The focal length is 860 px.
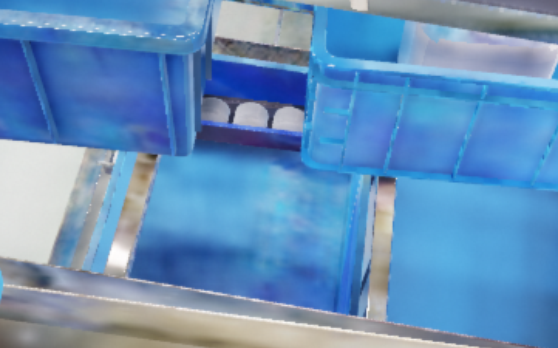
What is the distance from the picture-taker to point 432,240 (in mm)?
1259

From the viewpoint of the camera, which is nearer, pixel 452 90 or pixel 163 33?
pixel 163 33

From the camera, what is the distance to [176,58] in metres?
0.688

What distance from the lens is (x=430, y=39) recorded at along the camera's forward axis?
0.725m

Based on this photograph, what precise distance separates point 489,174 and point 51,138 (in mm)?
397

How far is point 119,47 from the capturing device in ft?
2.174

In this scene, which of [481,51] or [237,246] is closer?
[481,51]

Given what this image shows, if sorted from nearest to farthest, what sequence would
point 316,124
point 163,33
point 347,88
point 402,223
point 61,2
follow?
point 163,33 < point 347,88 < point 316,124 < point 61,2 < point 402,223

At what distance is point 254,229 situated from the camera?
1.241 m

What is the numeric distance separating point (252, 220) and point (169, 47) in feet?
2.022

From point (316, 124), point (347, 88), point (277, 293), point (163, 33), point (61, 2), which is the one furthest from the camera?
point (277, 293)

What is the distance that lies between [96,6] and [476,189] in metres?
0.669

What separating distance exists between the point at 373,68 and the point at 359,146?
105mm

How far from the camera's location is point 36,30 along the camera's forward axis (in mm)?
657

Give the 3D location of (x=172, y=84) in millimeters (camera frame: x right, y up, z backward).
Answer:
(-88, 74, -715)

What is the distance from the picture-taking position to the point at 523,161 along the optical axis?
76.6 centimetres

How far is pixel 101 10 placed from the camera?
2.984 ft

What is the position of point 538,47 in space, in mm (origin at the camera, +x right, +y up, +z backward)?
(212, 103, -717)

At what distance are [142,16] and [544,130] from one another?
0.424 metres

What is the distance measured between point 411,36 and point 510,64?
0.090 metres

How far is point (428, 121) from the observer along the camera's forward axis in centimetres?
73.4

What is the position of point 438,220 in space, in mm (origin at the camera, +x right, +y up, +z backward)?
(234, -69, -1280)
